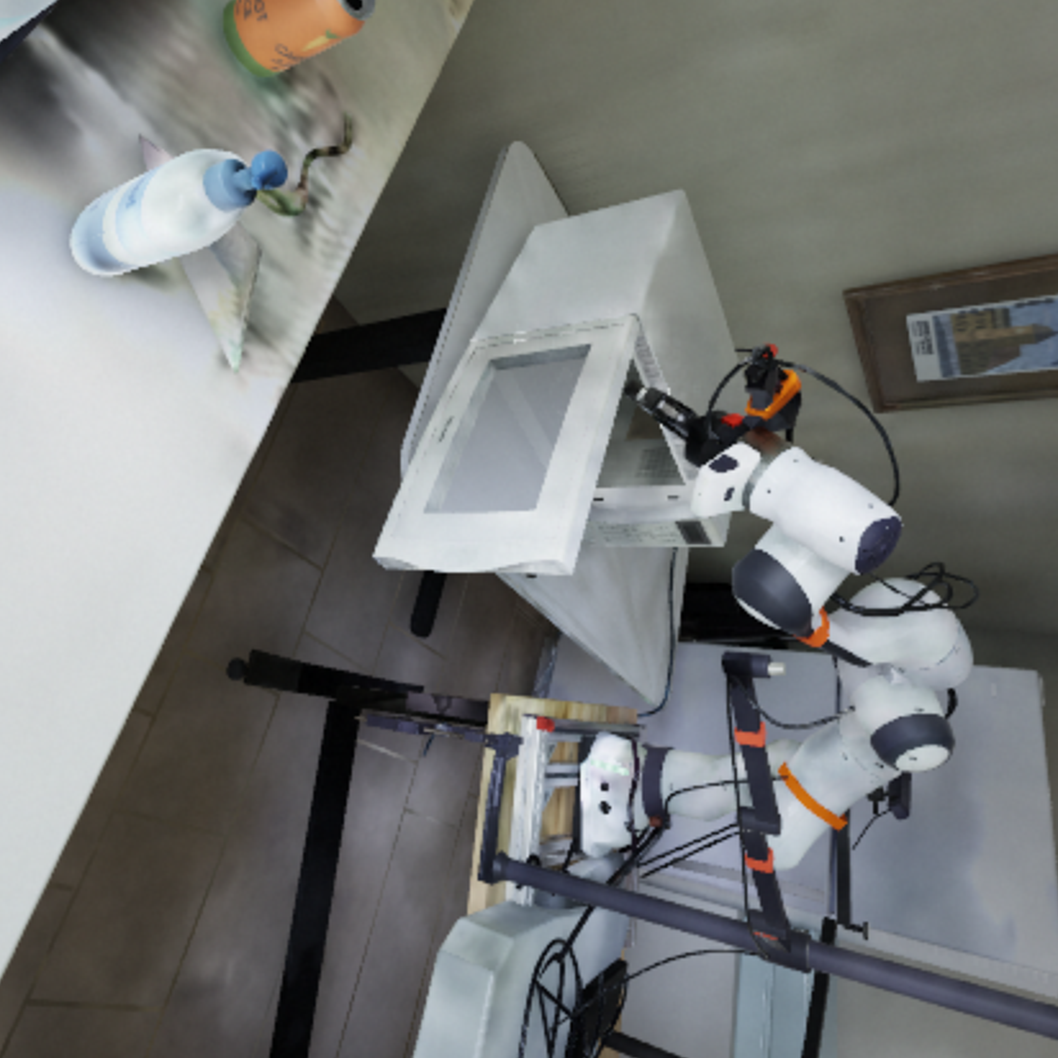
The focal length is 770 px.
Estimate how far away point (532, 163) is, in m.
1.547
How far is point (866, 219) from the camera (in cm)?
149.4
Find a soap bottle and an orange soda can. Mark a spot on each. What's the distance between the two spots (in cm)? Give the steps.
Soap bottle: at (211, 204), depth ≈ 48.9 cm
Orange soda can: at (283, 14), depth ≈ 62.1 cm
Offset in the image plane ≈ 19.5 cm
Depth offset = 62.1 − 48.9 = 13.2 cm
Distance = √(offset in the image plane² + depth offset²) = √(19.5² + 13.2²) = 23.5 cm
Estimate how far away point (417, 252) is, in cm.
190.6
